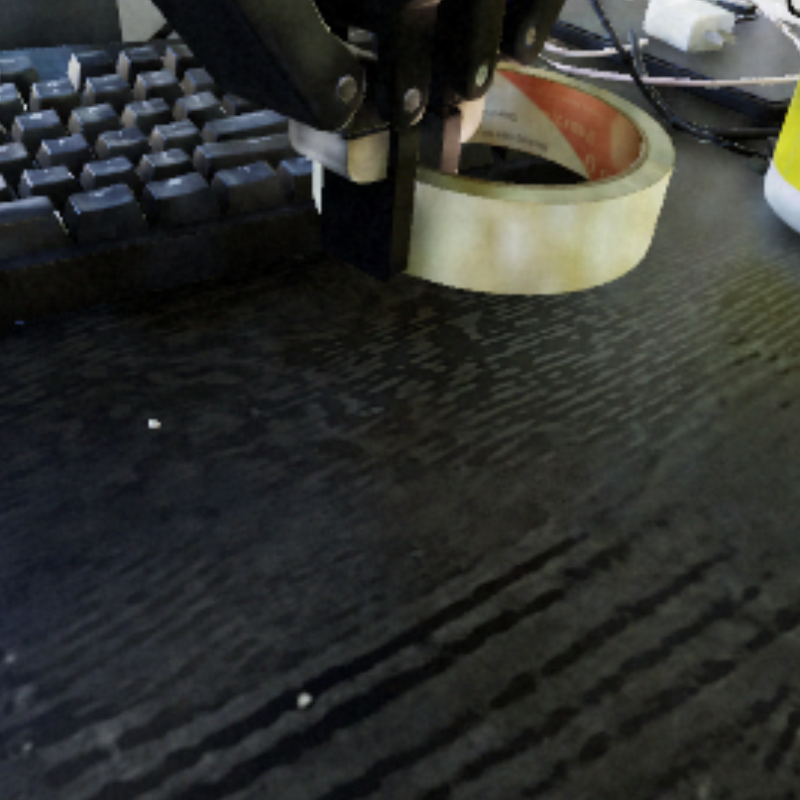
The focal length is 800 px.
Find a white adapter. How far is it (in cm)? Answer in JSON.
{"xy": [694, 31], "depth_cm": 53.2}
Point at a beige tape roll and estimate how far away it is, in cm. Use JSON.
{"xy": [623, 194], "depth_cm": 18.2}
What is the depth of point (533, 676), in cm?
17.5
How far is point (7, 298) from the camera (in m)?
0.24
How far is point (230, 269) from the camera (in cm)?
28.5
